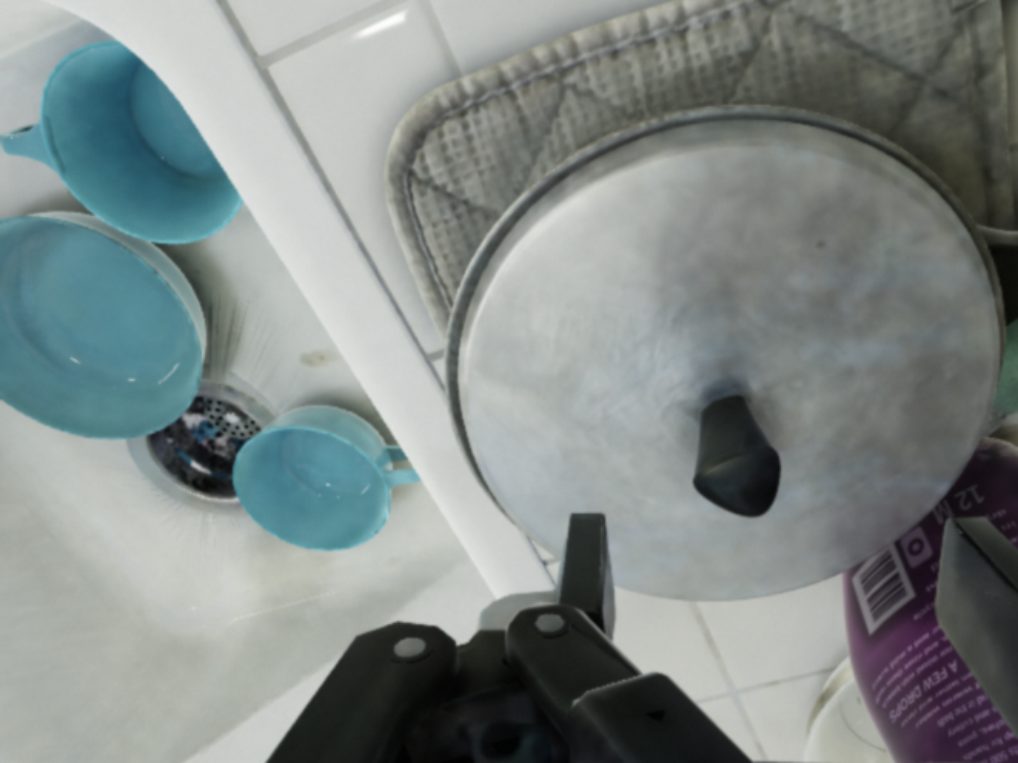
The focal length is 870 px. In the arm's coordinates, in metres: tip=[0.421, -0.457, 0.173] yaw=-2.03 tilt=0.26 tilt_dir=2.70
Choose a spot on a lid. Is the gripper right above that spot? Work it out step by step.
Lid: pixel (760, 305)
Going straight down, the gripper lands at: (720, 354)
Offset right in the picture: about 0.009 m
Offset up in the picture: about 0.014 m
Picture right, in the arm's axes = (cos(yaw), sin(yaw)) = (cos(-2.03), sin(-2.03)) = (-0.443, -0.896)
Picture up, in the arm's axes = (-sin(yaw), cos(yaw)) = (0.896, -0.443)
Move = offset right * picture right + offset up * picture up = 0.009 * (-0.443, -0.896) + 0.014 * (0.896, -0.443) = (0.009, -0.014) m
Goal = tip + move = (0.421, -0.457) + (0.009, -0.014) = (0.430, -0.471) m
Distance to move = sqrt(0.009^2 + (-0.014)^2) = 0.017 m
Lined up (within 0.02 m)? 0.017 < 0.02, so yes
